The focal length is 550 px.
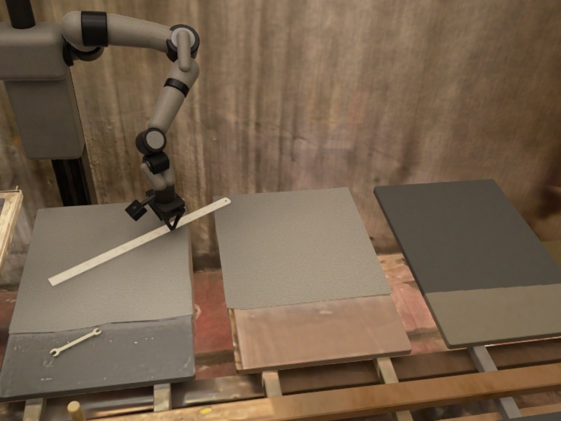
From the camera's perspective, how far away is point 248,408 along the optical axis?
1133mm

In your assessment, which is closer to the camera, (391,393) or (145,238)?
(391,393)

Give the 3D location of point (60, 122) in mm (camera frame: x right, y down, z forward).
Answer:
(-644, -258, 1615)

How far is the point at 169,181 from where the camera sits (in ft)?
4.703

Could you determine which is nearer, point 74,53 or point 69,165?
point 74,53

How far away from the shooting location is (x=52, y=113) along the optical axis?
1594 mm

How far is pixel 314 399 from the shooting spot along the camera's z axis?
1.157 metres

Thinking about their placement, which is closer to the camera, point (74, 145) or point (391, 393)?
point (391, 393)

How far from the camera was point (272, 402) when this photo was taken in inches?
45.14

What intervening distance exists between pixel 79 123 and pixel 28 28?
0.323 m

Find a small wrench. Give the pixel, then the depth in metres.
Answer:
(63,349), 1.225 metres

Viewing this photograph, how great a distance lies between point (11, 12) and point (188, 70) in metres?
0.478

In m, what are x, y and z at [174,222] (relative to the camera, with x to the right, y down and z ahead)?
(-0.291, 0.033, 1.518)

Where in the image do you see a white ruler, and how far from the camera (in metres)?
(120,249), 1.473 metres

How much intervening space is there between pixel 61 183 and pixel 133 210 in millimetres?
604

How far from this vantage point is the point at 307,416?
1.129 metres

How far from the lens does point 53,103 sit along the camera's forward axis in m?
1.574

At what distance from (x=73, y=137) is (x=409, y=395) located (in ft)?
3.900

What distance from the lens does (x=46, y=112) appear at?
159.0 centimetres
